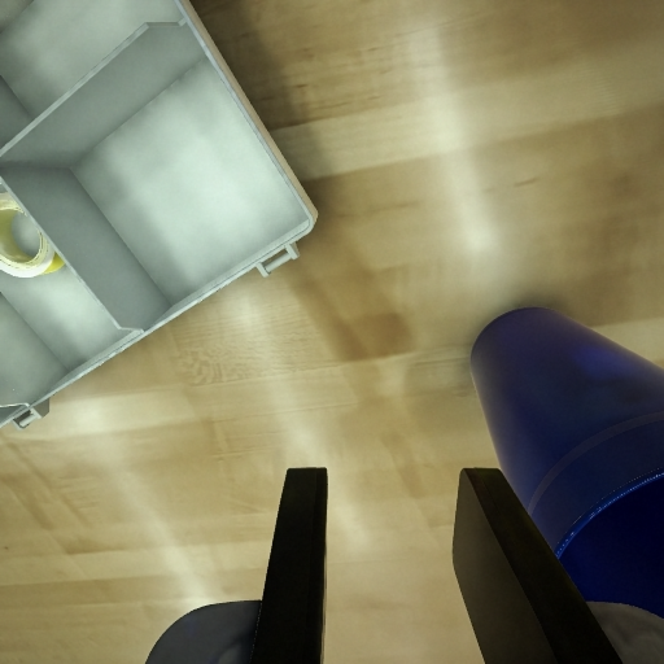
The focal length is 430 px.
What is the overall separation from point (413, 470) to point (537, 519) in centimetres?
16.5

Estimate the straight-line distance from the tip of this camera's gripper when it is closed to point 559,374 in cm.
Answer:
11.0

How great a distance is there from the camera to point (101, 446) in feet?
0.985

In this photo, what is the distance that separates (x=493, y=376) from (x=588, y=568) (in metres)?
0.081

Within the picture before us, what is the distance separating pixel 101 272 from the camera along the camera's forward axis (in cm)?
21.5

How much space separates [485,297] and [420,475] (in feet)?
0.412

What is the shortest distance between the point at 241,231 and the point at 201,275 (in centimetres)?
3.6

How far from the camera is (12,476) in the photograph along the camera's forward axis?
0.316m

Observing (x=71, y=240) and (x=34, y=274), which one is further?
(x=34, y=274)

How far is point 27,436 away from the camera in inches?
11.90

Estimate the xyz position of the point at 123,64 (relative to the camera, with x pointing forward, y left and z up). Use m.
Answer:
(0.174, 0.083, 0.107)

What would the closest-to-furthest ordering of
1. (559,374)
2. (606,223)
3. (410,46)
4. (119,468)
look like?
(559,374)
(410,46)
(606,223)
(119,468)

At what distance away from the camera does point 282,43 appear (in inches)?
8.16

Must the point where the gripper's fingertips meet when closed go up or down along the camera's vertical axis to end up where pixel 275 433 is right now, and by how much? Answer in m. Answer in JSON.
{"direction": "down", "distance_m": 0.033}

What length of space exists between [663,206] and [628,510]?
0.149 meters

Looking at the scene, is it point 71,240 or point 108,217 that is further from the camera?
point 108,217

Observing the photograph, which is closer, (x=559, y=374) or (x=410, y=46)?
(x=559, y=374)

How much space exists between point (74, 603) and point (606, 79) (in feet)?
1.669

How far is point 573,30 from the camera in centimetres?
19.6

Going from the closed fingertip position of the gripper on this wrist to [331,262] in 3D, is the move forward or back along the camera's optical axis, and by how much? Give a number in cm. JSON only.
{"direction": "forward", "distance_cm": 16.2}

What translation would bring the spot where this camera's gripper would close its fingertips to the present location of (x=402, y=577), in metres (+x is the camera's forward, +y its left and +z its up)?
(0.239, -0.042, -0.148)

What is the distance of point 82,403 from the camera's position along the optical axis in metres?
0.289

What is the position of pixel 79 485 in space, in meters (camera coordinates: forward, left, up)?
(0.314, 0.183, -0.111)

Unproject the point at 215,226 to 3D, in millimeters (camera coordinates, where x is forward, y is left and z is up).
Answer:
(238, 64, 58)

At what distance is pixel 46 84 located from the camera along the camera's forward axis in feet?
0.721

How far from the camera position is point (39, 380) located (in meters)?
0.256

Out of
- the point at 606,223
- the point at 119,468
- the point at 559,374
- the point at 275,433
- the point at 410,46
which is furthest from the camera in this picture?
the point at 119,468
